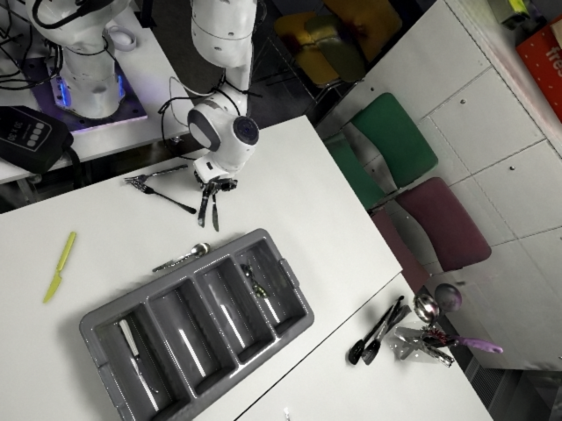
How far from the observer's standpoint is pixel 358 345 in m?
1.105

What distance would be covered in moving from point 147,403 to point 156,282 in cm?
28.8

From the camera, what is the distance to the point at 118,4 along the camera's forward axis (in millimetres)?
699

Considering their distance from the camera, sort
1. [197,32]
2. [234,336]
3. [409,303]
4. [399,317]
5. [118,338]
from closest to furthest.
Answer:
1. [197,32]
2. [118,338]
3. [234,336]
4. [399,317]
5. [409,303]

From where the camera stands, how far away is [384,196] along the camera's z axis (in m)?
1.857

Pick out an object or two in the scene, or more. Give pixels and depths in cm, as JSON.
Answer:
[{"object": "clear utensil jar", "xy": [402, 338], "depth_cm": 109.0}, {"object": "plum chair", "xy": [428, 207], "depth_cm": 167.7}, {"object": "green chair", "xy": [398, 146], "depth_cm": 174.7}, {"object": "grey utensil holder", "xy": [215, 328], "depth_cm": 83.4}]

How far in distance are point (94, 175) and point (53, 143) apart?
0.468 metres

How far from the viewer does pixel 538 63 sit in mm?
1464

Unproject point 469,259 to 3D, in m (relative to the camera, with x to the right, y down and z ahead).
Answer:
(0.926, 0.240, 1.612)

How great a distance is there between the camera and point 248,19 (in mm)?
561

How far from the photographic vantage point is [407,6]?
183.0cm

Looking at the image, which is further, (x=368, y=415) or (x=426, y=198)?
(x=426, y=198)

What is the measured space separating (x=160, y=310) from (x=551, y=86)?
5.946 ft

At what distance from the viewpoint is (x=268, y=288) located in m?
1.025

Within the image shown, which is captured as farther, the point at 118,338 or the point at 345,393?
the point at 345,393

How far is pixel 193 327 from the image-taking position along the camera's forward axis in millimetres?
892

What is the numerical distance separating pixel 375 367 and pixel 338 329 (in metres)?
0.182

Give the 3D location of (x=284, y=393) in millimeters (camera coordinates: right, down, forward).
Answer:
(9, 528, 946)
